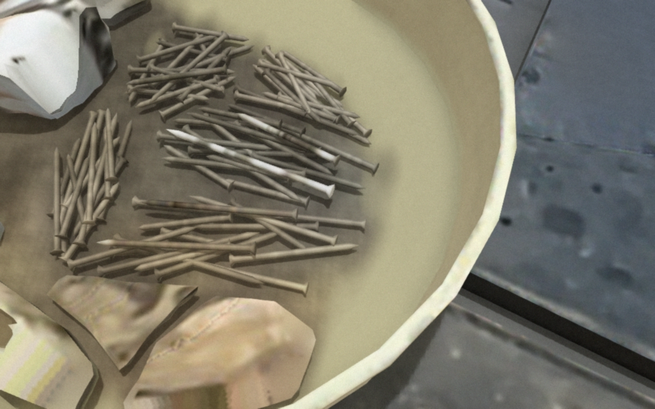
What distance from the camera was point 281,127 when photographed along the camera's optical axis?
243 mm

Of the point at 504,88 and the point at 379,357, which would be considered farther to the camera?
the point at 504,88

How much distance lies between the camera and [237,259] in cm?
21.5

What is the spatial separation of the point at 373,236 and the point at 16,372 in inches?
5.21

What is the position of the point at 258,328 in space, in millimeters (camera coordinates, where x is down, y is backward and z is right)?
(44, -200, -24)

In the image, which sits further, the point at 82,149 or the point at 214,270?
the point at 82,149

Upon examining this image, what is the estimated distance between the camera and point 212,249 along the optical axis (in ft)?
0.699

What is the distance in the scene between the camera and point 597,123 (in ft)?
0.852

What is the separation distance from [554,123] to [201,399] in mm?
192

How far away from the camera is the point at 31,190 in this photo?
23.8 cm

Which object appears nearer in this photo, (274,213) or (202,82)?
(274,213)

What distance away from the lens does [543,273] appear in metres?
0.227

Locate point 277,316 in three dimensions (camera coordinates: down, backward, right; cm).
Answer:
(4.0, -20.2, -1.8)

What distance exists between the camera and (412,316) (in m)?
0.157

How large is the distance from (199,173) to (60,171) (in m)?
0.058

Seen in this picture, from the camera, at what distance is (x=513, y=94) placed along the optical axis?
19.2 centimetres

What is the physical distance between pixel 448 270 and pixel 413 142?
8.6cm
